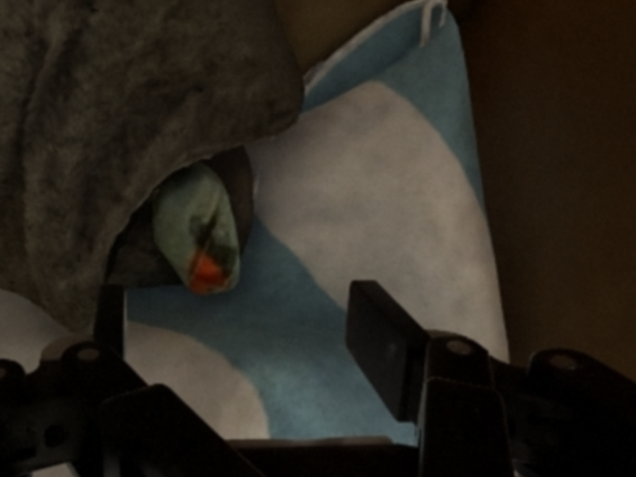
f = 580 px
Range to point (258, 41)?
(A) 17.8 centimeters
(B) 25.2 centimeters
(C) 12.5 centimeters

B

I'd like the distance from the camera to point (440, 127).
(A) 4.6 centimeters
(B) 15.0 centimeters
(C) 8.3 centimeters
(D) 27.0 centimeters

D

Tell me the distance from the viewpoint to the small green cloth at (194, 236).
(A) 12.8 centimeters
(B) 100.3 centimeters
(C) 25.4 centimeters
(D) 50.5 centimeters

C

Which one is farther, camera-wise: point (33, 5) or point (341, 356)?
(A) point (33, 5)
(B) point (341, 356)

B

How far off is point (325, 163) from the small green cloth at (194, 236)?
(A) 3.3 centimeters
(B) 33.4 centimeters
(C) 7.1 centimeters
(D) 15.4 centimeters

C

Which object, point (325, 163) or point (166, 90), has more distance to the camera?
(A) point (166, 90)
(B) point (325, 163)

B

